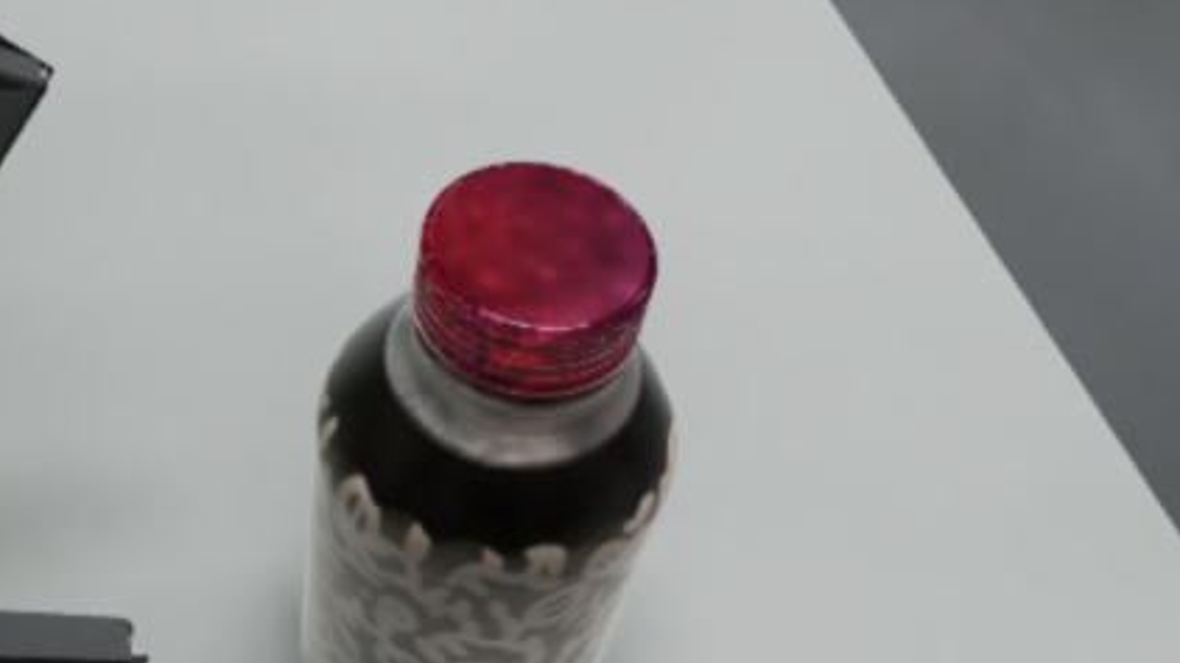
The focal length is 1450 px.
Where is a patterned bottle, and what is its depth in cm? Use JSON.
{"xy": [409, 644], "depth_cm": 26.1}
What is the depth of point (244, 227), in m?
0.40
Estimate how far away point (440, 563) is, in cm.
23.9
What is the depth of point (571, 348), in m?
0.22
